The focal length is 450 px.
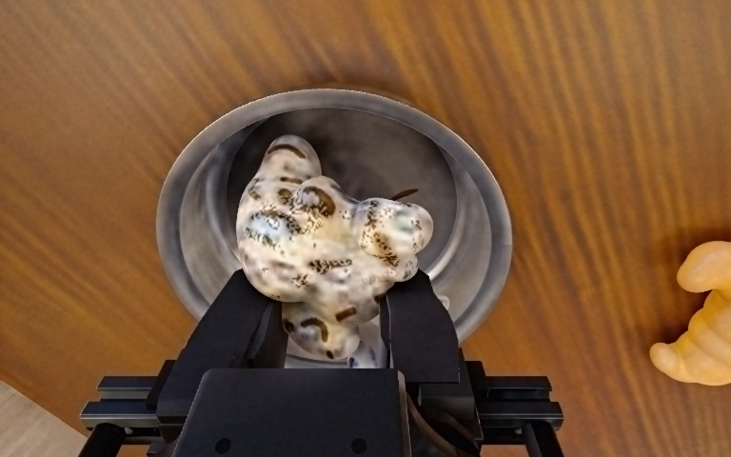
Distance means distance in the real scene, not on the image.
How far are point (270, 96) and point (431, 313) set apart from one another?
6.2 cm

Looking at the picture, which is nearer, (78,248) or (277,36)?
(277,36)

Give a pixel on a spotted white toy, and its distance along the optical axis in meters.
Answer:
(312,277), 0.105 meters

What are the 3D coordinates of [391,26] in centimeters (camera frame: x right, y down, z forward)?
(0.7, -5.5, 12.1)

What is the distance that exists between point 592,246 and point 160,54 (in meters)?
0.153

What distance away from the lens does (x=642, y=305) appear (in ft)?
0.567

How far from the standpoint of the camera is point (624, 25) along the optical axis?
0.119m

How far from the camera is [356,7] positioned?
4.68 inches

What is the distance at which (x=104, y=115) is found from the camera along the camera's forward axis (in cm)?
13.7

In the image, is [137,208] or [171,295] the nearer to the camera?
[137,208]

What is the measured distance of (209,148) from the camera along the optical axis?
11.0 centimetres

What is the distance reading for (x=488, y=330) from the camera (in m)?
0.182

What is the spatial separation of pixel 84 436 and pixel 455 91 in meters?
0.249

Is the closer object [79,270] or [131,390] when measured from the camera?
[131,390]

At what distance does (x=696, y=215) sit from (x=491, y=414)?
11.3 centimetres

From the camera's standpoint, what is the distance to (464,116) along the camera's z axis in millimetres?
134

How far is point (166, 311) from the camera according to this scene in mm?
182

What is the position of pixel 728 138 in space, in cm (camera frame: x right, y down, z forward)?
(11.0, -2.7, 13.6)
